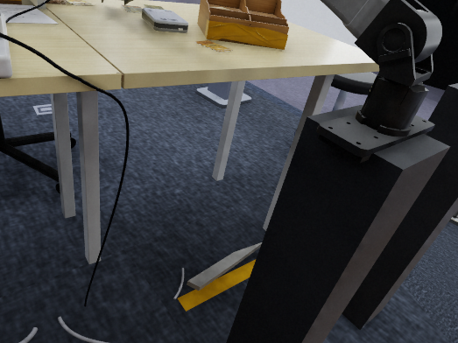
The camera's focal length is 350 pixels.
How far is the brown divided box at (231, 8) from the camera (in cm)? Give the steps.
Actual span ≈ 21.1 cm
Edges: (199, 4), (284, 15)
Span in the image = √((284 - 199)² + (15 - 4)²) = 86 px
Distance = focal length · actual span / span in the image = 350 · 21.1 / 86 = 85.9 cm
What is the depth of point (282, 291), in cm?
60.1
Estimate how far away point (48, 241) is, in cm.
119.7
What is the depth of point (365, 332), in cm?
111.1
